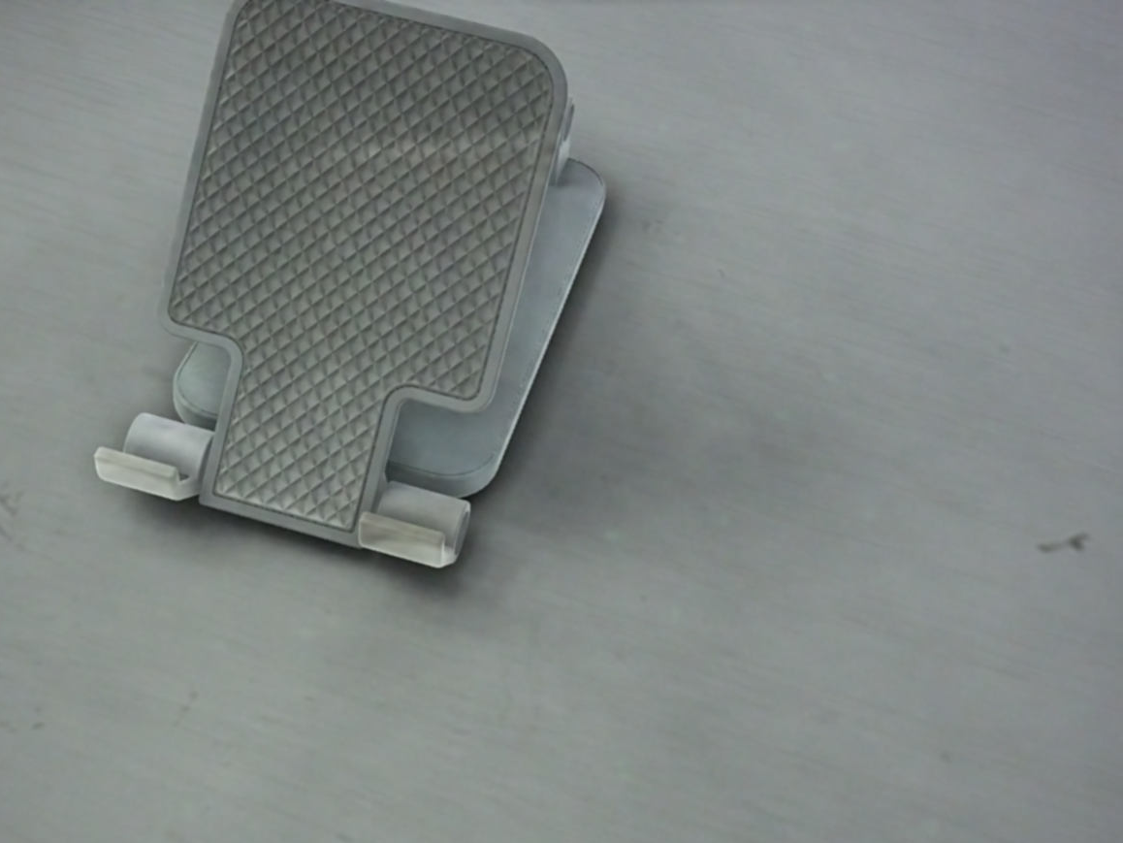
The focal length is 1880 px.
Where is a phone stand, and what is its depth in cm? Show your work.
Pixel: (368, 305)
Endpoints: (290, 528), (442, 14)
Span in pixels = √((442 - 290)² + (528 - 14)²) = 536 px
Physical span ≈ 9.7 cm
Distance from the camera = focal length × physical span / span in pixels = 1880 × 9.7 / 536 = 34.0 cm
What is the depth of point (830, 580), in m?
0.36
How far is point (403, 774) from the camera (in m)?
0.32
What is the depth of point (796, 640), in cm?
34.5
